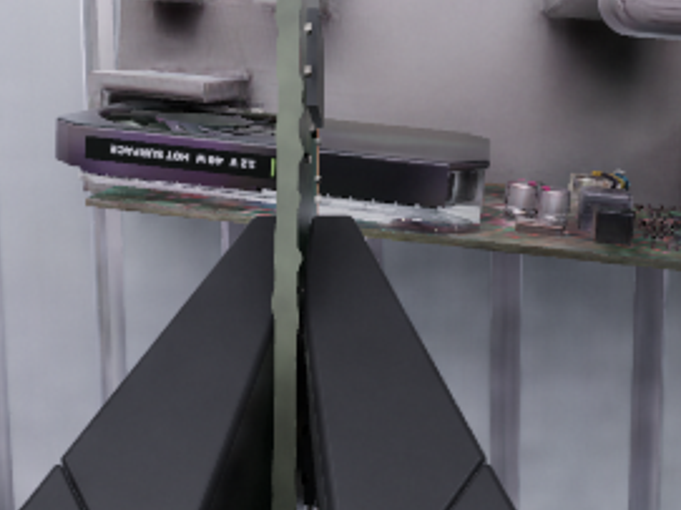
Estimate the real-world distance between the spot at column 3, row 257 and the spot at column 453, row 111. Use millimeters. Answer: Approx. 147 millimeters.
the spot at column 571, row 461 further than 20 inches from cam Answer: Nope.
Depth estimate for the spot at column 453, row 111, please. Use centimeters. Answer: Approx. 24.7 centimeters.
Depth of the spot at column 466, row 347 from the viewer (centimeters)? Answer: Approx. 26.8 centimeters.
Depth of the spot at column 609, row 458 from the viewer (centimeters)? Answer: Approx. 26.7 centimeters.
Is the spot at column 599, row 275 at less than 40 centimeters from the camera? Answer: Yep.
